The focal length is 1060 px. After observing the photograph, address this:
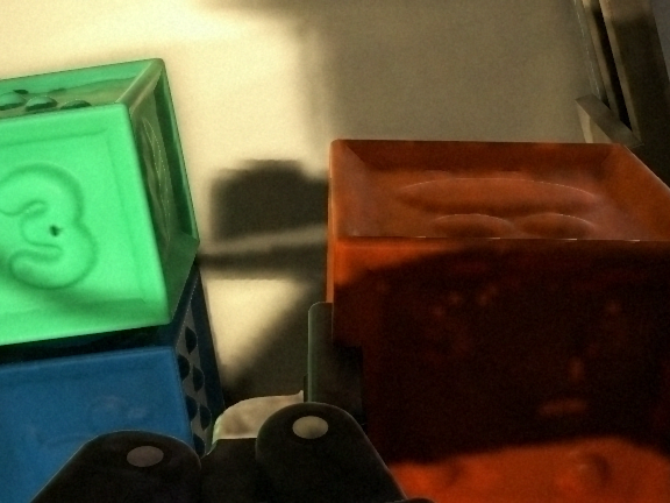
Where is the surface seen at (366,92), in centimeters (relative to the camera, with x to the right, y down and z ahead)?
(0.9, -4.2, 28.4)

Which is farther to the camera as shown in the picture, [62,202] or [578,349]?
[62,202]

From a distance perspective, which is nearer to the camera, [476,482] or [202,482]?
[202,482]

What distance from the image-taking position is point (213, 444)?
0.425 ft

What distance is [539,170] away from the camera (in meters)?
0.187

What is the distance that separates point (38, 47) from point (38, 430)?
100 mm

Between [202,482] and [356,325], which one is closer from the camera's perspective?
[202,482]

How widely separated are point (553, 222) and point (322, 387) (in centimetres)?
4.6

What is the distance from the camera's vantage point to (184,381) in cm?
27.8

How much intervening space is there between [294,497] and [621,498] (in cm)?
7.1

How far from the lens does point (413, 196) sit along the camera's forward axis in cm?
16.9

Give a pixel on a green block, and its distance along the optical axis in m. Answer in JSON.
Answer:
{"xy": [37, 172], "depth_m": 0.241}

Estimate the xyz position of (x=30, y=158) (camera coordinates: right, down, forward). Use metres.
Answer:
(-0.070, -0.021, 0.241)

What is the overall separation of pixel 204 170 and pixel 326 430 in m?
0.181

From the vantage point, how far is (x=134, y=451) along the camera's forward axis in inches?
4.53

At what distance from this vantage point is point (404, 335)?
0.150 m

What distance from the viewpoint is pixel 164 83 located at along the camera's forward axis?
0.280 metres

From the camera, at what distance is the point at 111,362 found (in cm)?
25.4
